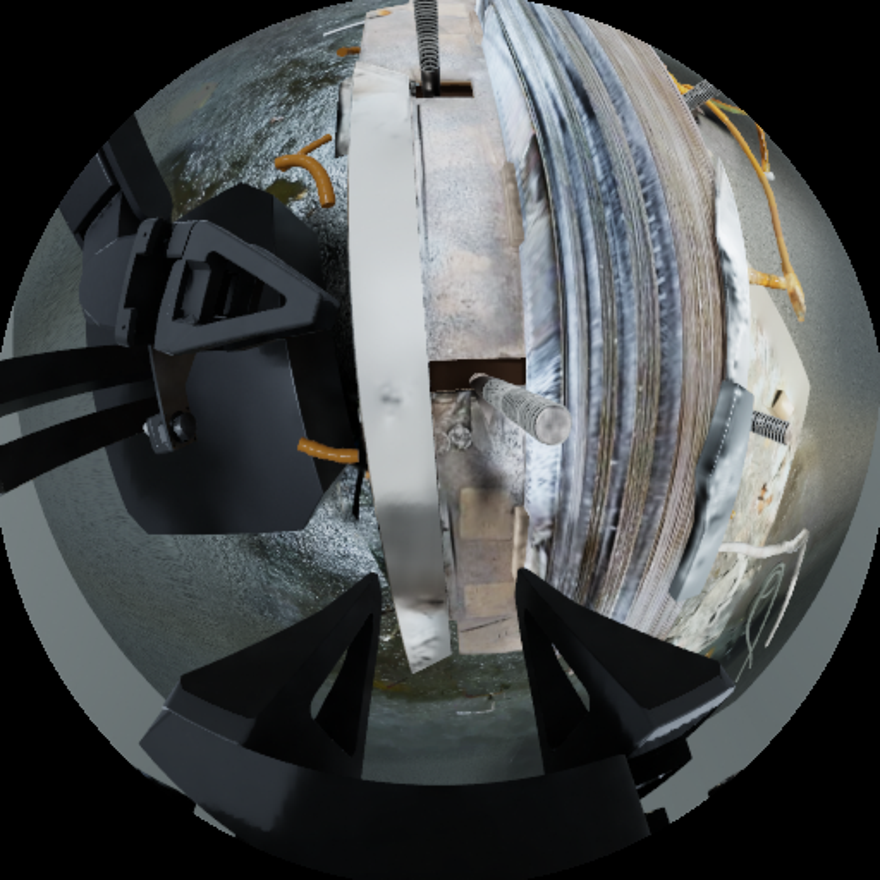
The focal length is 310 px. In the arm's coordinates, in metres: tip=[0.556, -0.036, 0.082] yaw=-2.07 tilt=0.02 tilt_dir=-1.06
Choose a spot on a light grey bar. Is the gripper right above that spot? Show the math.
Light grey bar: at (377, 105)
Where the gripper would land: (444, 497)
Error right in the picture ≈ -0.030 m
Error up in the picture ≈ 0.234 m
Picture right, in the arm's axes = (cos(yaw), sin(yaw)) = (cos(-2.07), sin(-2.07)) = (-0.479, -0.878)
Picture up, in the arm's axes = (-sin(yaw), cos(yaw)) = (0.878, -0.479)
Move = error right × picture right + error up × picture up = -0.030 × (-0.479, -0.878) + 0.234 × (0.878, -0.479) = (0.220, -0.086) m
New position = tip + move = (0.556, -0.036) + (0.220, -0.086) = (0.776, -0.122) m
Length of the move = √(0.220² + (-0.086)²) = 0.236 m
Lined up (within 0.02 m)? 0.236 ≥ 0.02, so no
